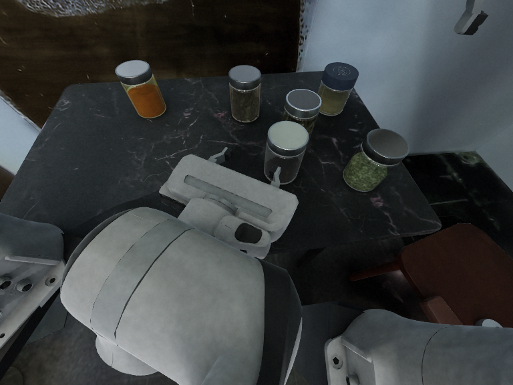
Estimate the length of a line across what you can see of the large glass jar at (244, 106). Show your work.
True size ≈ 8.8 cm
Edge pixels: (244, 90), (244, 122)
Size in the image = 122 - 90 = 32 px
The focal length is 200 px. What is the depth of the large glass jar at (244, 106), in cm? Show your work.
Distance from the camera = focal length * true size / size in the image = 200 * 8.8 / 32 = 55.0 cm
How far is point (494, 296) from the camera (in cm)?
61.7
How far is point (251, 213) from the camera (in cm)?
27.5
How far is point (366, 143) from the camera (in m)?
0.378
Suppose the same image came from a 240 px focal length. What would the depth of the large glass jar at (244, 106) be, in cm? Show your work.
Distance from the camera = focal length * true size / size in the image = 240 * 8.8 / 32 = 66.0 cm
